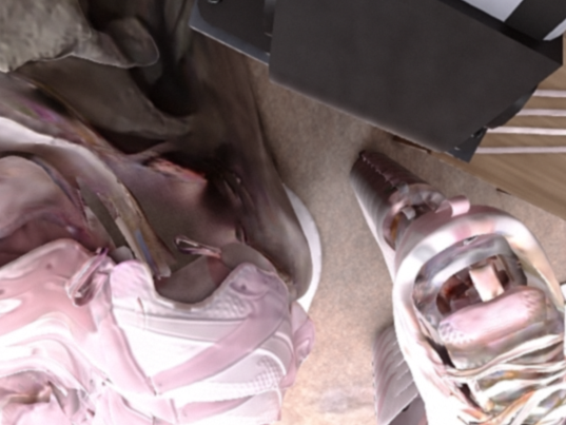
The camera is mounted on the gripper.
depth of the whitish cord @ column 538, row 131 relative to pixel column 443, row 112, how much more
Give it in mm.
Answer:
Approximately 266 mm.
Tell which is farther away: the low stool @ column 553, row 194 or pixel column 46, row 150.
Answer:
The low stool @ column 553, row 194.
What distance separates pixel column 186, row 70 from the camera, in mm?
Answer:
Approximately 359 mm.
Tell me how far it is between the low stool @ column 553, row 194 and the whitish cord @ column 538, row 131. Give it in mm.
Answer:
Approximately 91 mm.
